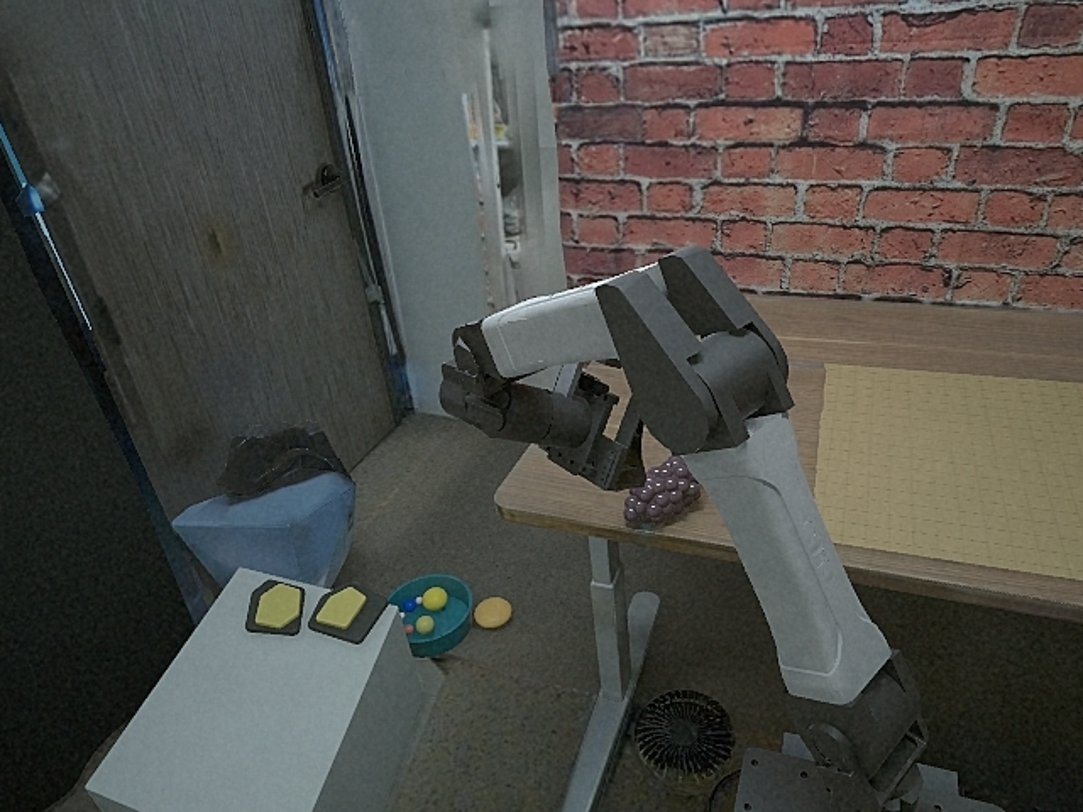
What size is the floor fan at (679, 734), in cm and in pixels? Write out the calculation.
Physical size ≈ 21.2 cm
Edges: (648, 703), (722, 777)
Size in the image = √((722 − 648)² + (777 − 703)²) = 105 px
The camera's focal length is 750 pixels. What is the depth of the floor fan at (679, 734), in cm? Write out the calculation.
Depth = focal length × physical size / size in the image = 750 × 21.2 / 105 = 151.4 cm
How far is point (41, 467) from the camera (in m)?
1.507
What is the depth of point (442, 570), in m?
2.167
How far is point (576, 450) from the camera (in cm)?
78.3
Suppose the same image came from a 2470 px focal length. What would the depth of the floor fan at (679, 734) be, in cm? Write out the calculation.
Depth = focal length × physical size / size in the image = 2470 × 21.2 / 105 = 498.7 cm
